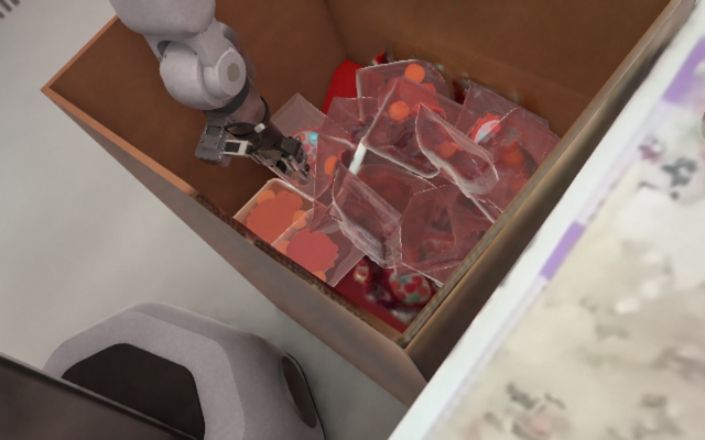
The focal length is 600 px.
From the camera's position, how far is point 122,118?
79.9cm

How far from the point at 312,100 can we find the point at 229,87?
365 millimetres

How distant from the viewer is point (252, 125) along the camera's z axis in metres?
0.736

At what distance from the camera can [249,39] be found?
89.5 cm

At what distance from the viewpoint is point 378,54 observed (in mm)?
999

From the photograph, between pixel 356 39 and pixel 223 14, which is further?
pixel 356 39

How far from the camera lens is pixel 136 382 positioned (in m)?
1.001

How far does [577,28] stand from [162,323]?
2.655 ft

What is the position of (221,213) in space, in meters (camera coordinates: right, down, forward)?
(-0.117, -0.005, 0.534)

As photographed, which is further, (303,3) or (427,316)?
(303,3)

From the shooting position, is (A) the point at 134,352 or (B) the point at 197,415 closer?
(B) the point at 197,415

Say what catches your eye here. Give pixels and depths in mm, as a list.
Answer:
- bagged red crab toys (387,211): 860 mm

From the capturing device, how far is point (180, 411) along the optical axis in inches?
37.56

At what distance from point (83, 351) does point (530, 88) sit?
0.868m

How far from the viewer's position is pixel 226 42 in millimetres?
705

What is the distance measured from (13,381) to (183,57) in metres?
0.508

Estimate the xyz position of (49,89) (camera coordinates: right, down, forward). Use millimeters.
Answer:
(-356, -153, 701)

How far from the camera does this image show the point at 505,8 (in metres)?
0.709
